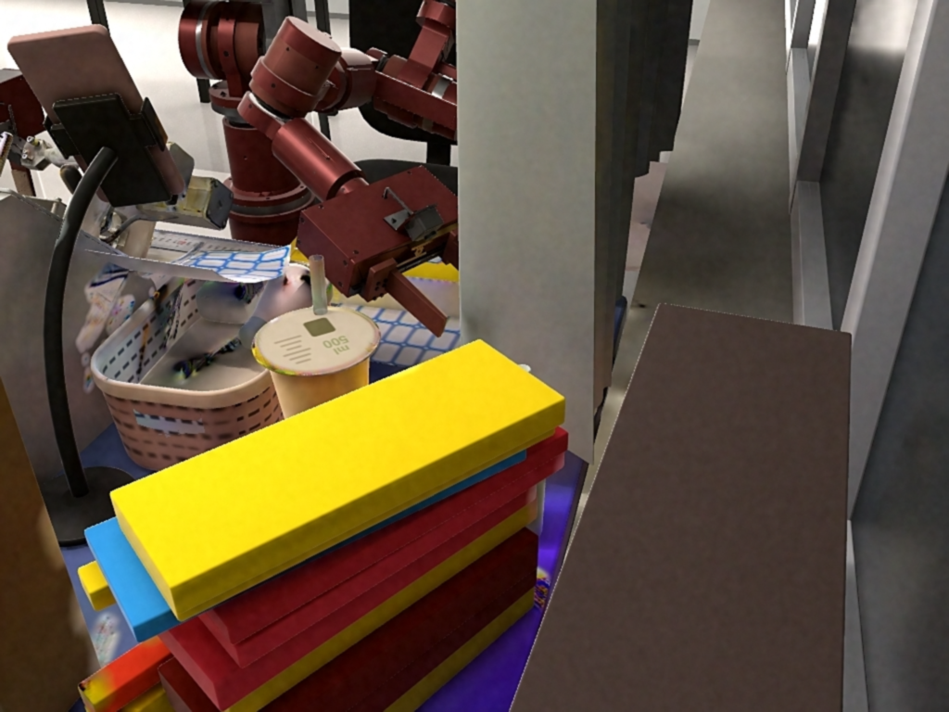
I need to know which of the phone holder seen at [130, 167] and the yellow block seen at [392, 433] is farther from the camera.
Answer: phone holder
Okay, and how long is the yellow block seen at [392, 433] (millimeters)?
Answer: 230
